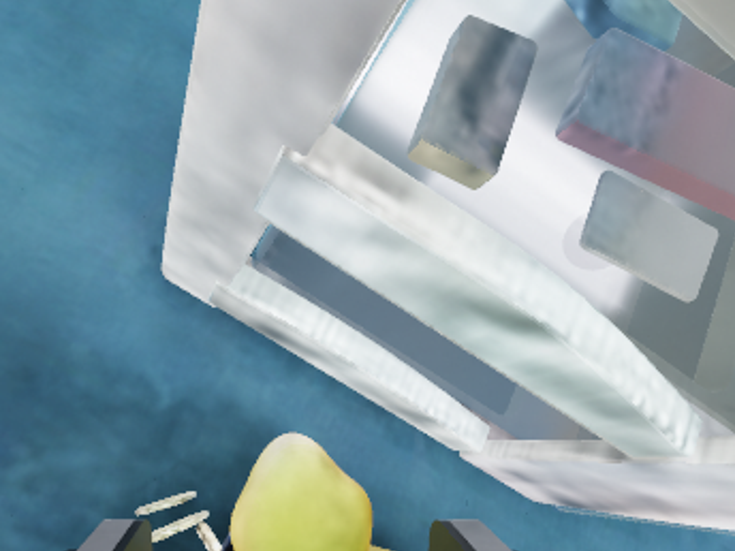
Q1. Find the depth of point (1, 218). Measure in metres.
A1. 0.126 m from the camera.

Q2. How far is point (150, 35) from where the picture was taken, in metres?
A2. About 0.168 m.

Q3. please estimate depth for point (88, 240)
Measure in metres.
A3. That's 0.135 m.

Q4. How far away does point (97, 387) sit from the point where this was shot, in metres?
A4. Estimated at 0.121 m.

Q5. How far away does point (366, 176) sit from the point where this was shot, in metres?
A5. That's 0.081 m.

